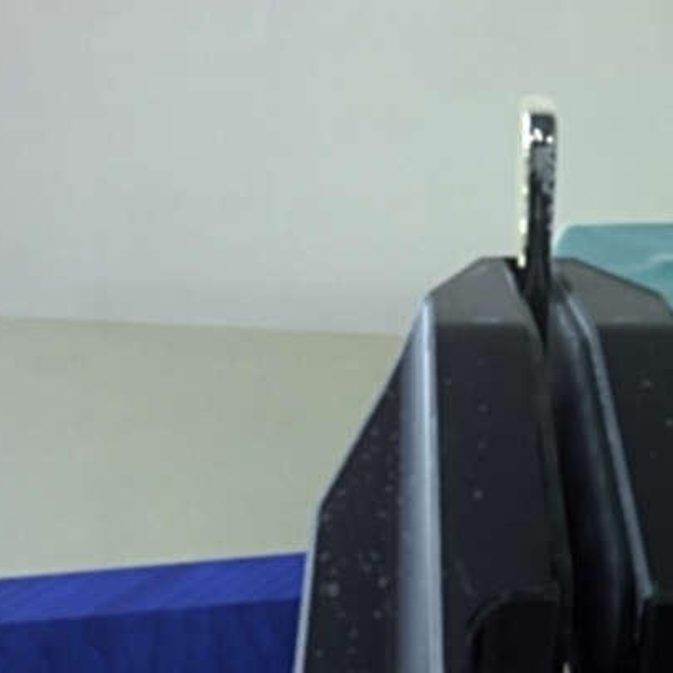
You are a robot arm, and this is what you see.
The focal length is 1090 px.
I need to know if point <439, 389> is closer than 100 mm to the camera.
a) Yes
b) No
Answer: a)
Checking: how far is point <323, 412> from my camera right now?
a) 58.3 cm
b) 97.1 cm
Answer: a)
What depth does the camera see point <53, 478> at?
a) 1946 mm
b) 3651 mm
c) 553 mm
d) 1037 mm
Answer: c)
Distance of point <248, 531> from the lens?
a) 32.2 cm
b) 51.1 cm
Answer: b)
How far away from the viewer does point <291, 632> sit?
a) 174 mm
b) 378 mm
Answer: a)
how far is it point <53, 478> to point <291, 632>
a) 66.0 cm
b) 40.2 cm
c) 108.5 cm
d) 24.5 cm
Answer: b)
